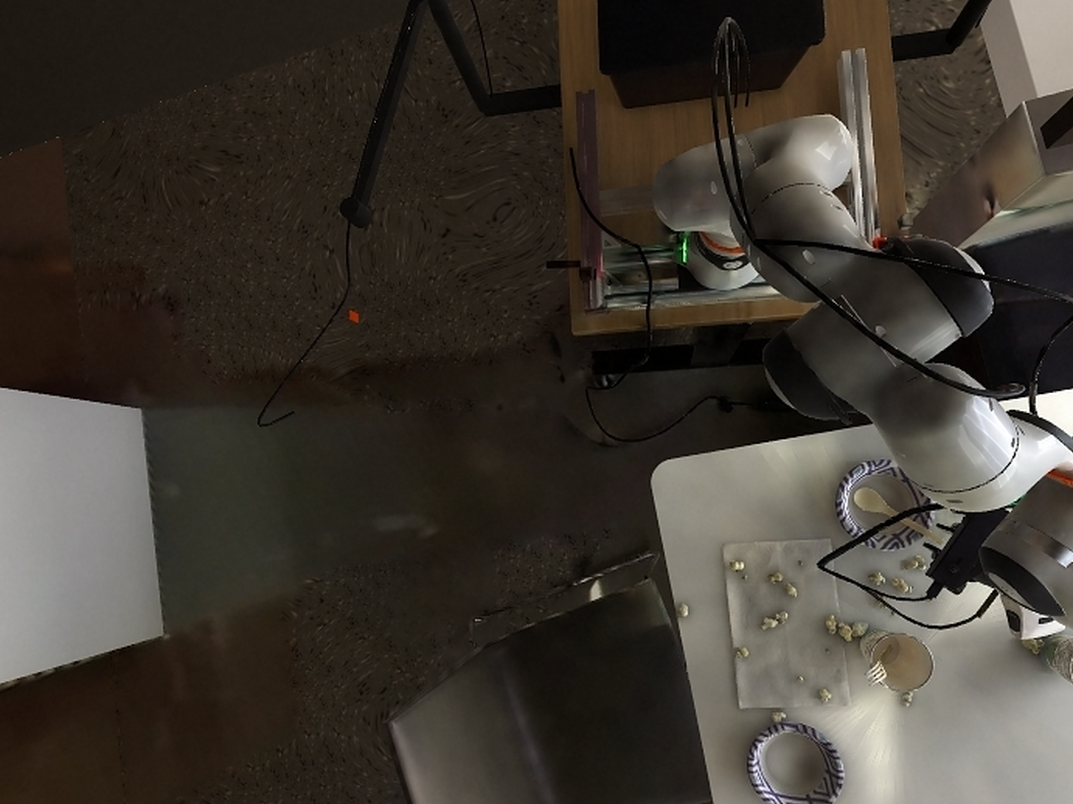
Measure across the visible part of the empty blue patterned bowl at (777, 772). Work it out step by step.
Actual size ≈ 15.0 cm
Edges: (763, 800), (827, 737)
Size in the image = √((827 - 763)² + (800 - 737)²) = 90 px
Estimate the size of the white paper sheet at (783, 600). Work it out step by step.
Actual size ≈ 28.1 cm
Edges: (777, 541), (795, 707)
Size in the image = √((795 - 777)² + (707 - 541)²) = 167 px
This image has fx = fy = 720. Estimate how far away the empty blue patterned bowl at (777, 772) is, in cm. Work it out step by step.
Distance = focal length × actual size / size in the image = 720 × 15.0 / 90 = 120.0 cm
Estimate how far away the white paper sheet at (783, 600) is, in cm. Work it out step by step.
Distance = focal length × actual size / size in the image = 720 × 28.1 / 167 = 121.1 cm
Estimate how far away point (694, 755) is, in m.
1.52
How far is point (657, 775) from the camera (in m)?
1.54
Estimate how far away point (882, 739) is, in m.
1.19
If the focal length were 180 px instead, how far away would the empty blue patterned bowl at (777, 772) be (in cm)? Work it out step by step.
Distance = focal length × actual size / size in the image = 180 × 15.0 / 90 = 30.0 cm
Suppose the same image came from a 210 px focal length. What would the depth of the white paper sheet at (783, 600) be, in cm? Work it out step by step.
Distance = focal length × actual size / size in the image = 210 × 28.1 / 167 = 35.3 cm
